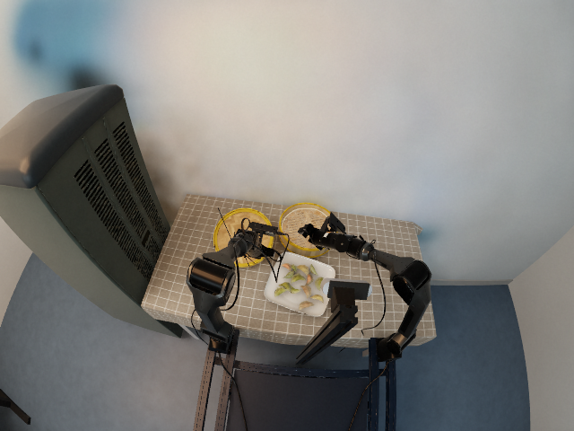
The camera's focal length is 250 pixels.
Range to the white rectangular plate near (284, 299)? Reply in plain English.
About 93.6 centimetres from the camera.
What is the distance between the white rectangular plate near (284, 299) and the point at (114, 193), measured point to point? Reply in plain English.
Best guess: 73.7 centimetres.
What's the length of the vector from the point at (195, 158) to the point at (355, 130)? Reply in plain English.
That's roughly 71.5 centimetres.
